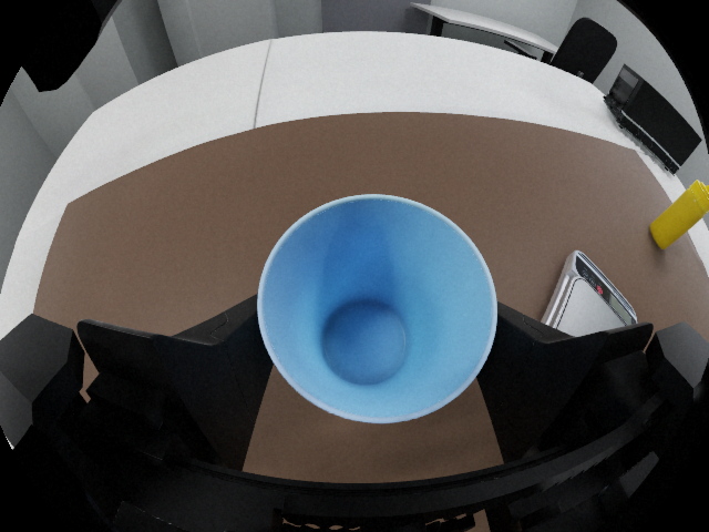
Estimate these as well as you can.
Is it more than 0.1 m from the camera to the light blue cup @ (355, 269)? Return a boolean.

True

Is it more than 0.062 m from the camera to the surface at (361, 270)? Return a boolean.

True

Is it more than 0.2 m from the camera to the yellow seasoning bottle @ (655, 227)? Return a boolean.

True

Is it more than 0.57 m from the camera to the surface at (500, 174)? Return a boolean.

False

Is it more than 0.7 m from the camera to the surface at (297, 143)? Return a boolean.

False

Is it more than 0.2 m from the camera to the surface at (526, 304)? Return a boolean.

True

